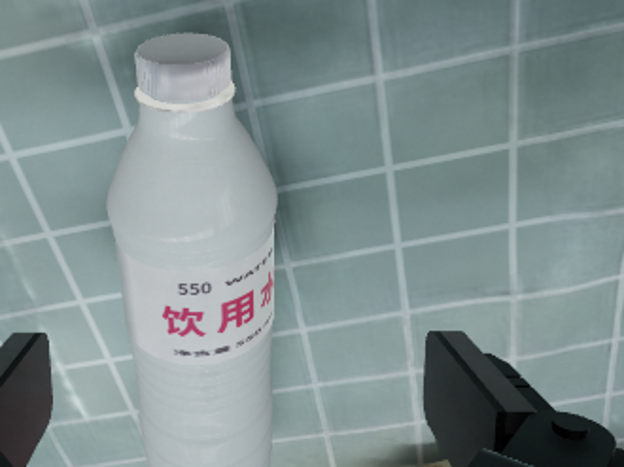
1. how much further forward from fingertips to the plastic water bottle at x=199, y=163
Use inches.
2.0in.
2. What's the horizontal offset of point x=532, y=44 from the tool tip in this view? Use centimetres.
10.6cm to the right.
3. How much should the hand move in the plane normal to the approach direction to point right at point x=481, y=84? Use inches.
3.6in to the right, 2.5in up.
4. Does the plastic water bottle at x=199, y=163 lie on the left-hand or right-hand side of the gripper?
Left.
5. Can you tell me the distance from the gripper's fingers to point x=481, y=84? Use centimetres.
14.9cm.
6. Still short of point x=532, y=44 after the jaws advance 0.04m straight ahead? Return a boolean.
True
